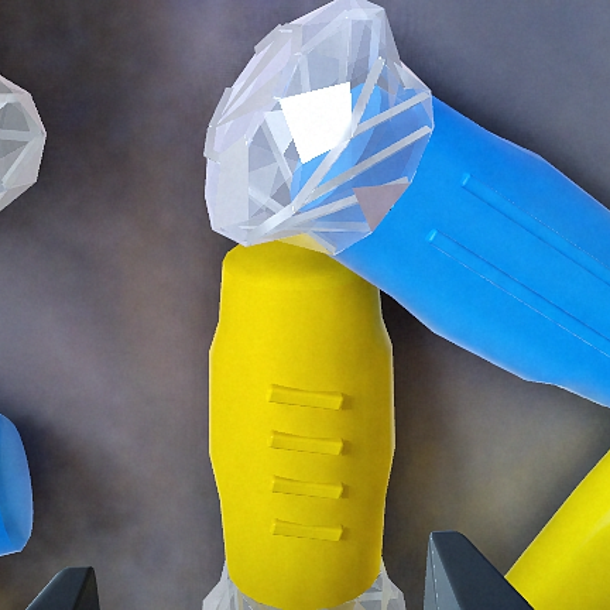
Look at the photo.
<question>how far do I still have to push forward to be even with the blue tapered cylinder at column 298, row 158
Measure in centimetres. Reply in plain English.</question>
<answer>Depth-wise, along the approach, the blue tapered cylinder at column 298, row 158 lies in front of the fingers by 0.8 cm.</answer>
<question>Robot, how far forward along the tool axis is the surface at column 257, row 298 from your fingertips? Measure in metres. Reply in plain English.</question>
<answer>The approach depth from the fingertips to the surface at column 257, row 298 is about 0.019 m.</answer>
